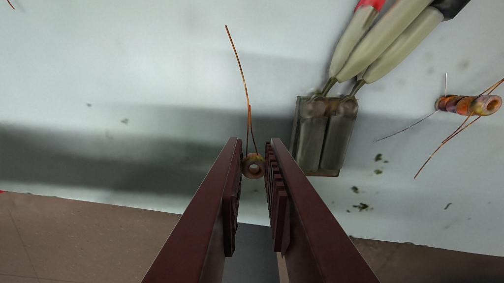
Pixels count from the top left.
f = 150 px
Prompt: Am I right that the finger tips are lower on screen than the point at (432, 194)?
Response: No.

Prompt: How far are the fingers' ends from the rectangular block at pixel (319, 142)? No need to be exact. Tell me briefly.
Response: Something like 6 centimetres.

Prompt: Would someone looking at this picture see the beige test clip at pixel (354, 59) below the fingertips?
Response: No.

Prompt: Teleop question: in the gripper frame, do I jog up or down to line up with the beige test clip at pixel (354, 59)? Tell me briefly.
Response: Move the gripper up.

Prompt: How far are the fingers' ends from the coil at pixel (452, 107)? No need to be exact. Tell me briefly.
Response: Something like 15 centimetres.

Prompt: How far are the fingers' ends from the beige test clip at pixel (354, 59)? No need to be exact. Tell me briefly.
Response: Something like 8 centimetres.

